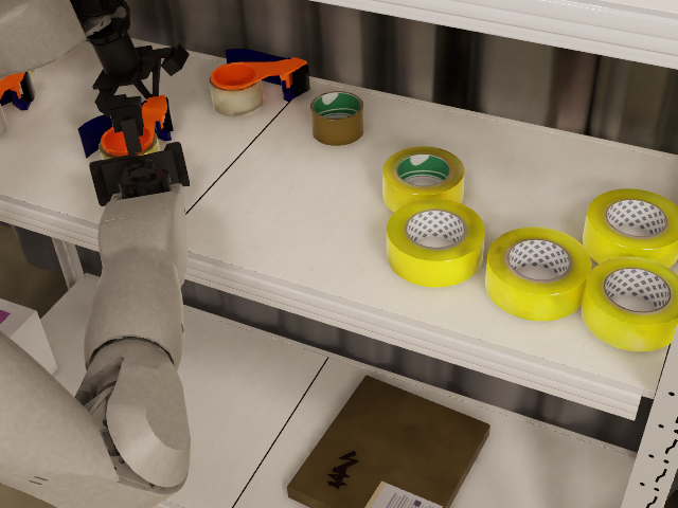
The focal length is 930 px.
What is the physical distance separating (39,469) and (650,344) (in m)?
0.725

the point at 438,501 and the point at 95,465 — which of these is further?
the point at 438,501

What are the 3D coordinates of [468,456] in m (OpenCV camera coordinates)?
(0.260, 0.407, 1.857)

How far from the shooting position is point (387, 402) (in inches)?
77.50

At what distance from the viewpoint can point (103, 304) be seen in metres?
0.989

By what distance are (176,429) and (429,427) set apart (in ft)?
3.659

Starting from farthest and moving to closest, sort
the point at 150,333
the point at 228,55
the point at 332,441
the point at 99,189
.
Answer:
the point at 332,441
the point at 228,55
the point at 99,189
the point at 150,333

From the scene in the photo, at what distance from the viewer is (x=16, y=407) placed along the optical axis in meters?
0.739

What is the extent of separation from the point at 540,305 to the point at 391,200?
29.3cm

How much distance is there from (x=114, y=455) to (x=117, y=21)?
0.778 meters

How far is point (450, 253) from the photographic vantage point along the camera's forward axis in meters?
1.211

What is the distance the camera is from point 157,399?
875 mm

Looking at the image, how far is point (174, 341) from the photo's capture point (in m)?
0.981

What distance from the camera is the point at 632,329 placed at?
1109 mm

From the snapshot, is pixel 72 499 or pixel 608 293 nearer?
pixel 72 499

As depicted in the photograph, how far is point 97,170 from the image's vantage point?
1331mm

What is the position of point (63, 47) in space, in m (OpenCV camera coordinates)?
(-0.389, -0.292, 1.306)
